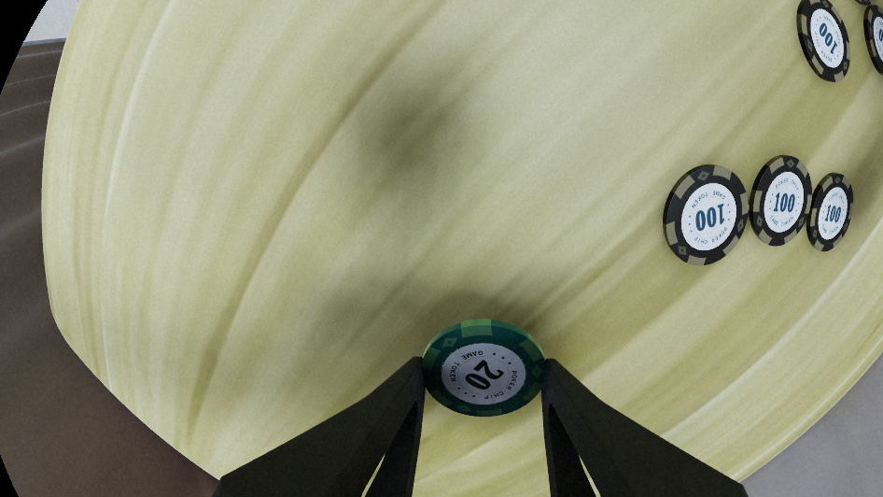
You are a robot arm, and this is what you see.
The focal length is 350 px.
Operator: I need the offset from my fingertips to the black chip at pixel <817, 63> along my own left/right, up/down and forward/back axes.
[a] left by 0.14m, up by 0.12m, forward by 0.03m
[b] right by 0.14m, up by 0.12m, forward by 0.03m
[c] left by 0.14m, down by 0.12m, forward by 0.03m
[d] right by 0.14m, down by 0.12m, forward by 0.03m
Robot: [b] right by 0.14m, up by 0.12m, forward by 0.03m
